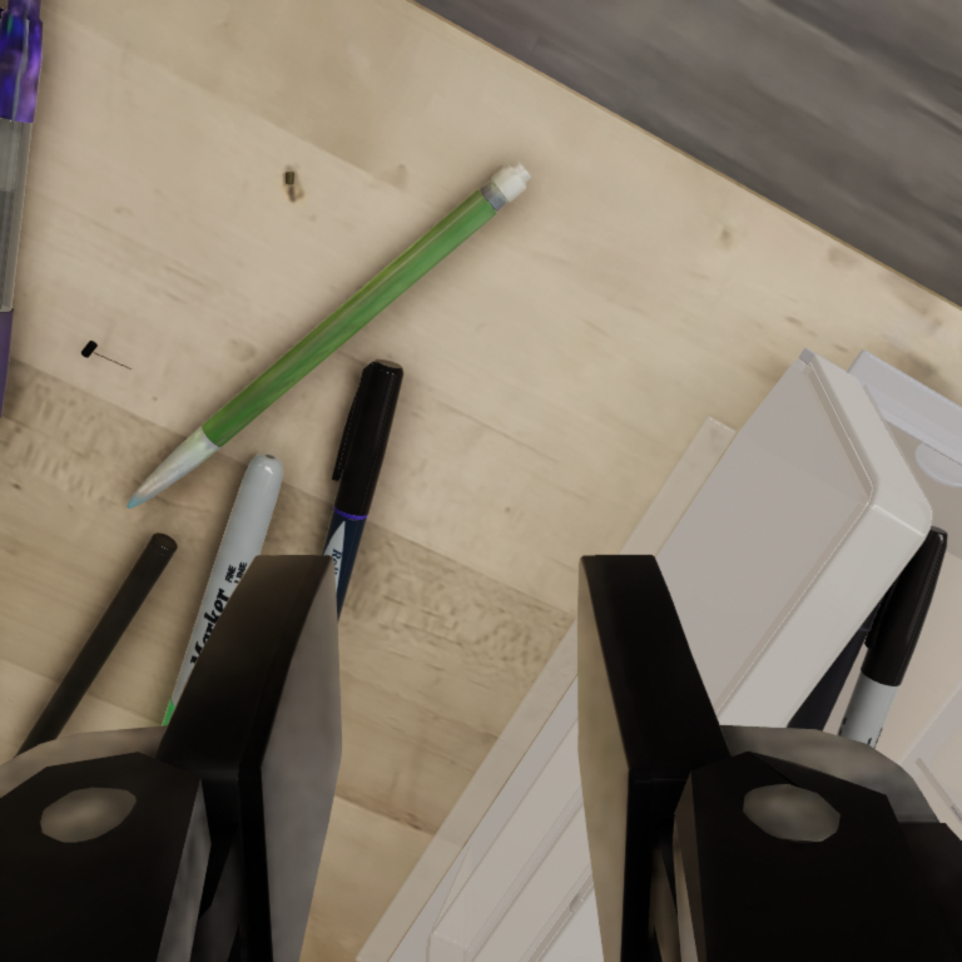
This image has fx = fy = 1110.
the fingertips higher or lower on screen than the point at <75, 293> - lower
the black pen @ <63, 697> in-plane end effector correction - left 12.7 cm, down 12.2 cm
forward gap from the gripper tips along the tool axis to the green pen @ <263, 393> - 21.1 cm
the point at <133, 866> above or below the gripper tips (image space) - below
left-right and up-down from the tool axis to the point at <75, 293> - left 11.1 cm, up 0.2 cm
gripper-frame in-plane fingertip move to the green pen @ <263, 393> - left 5.9 cm, down 2.6 cm
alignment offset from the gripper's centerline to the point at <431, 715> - left 1.4 cm, down 13.5 cm
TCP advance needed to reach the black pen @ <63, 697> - 21.1 cm
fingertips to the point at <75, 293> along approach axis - 21.7 cm
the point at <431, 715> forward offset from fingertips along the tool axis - 22.3 cm
